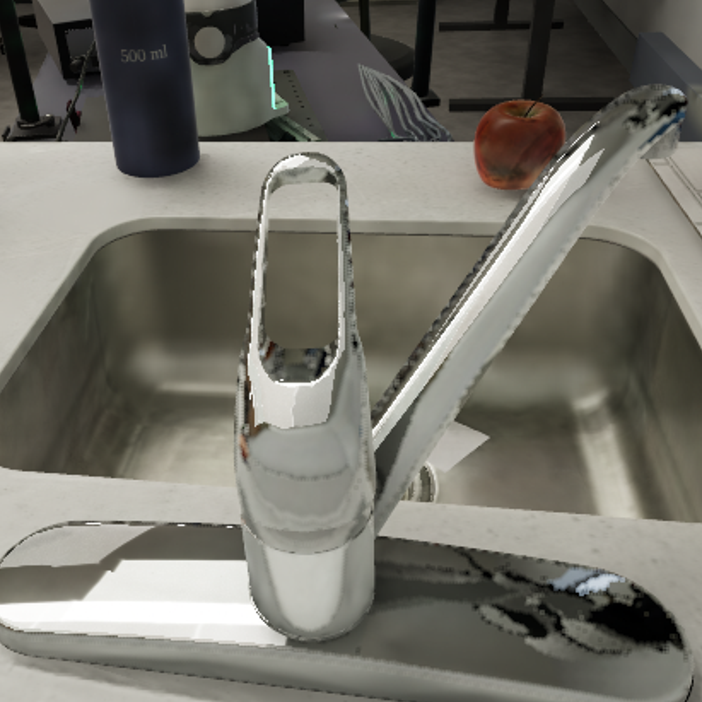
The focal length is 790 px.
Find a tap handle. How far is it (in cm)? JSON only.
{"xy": [327, 414], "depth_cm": 23.4}
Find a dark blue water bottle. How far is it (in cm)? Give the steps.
Location: (154, 62)
Endpoints: (97, 50), (187, 40)
Size in pixels = sqrt((187 - 97)^2 + (50 - 40)^2) = 91 px
True size: about 7.0 cm
Depth = focal length * true size / size in pixels = 790 * 7.0 / 91 = 60.8 cm
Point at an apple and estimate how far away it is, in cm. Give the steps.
Location: (506, 132)
Endpoints: (482, 180), (544, 104)
Size in pixels = sqrt((544 - 482)^2 + (180 - 104)^2) = 98 px
True size: about 6.9 cm
Depth = focal length * true size / size in pixels = 790 * 6.9 / 98 = 55.6 cm
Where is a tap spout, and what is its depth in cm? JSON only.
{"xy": [521, 277], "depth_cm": 27.9}
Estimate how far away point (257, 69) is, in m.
0.942
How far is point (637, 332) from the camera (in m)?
0.551
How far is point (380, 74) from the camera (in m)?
1.235
